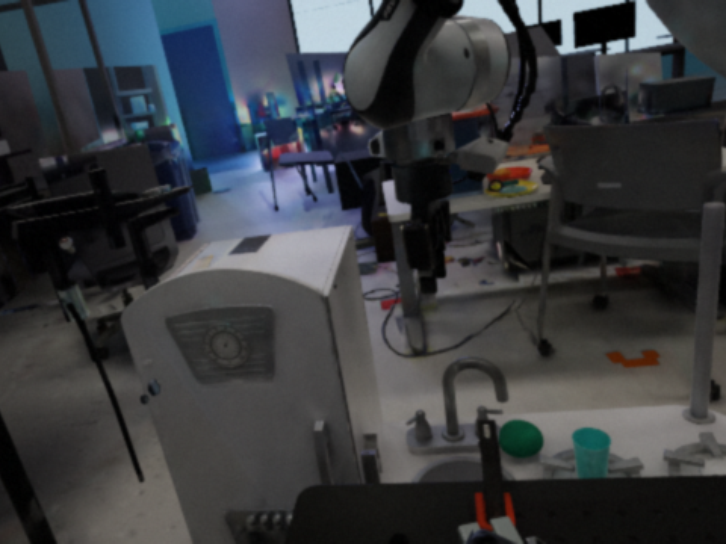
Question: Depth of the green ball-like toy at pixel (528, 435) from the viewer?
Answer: about 86.1 centimeters

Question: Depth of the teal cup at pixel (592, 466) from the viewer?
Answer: about 78.7 centimeters

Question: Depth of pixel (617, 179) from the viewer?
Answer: about 165.9 centimeters

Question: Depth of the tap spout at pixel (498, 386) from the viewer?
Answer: about 87.5 centimeters

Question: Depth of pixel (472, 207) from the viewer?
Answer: about 192.3 centimeters

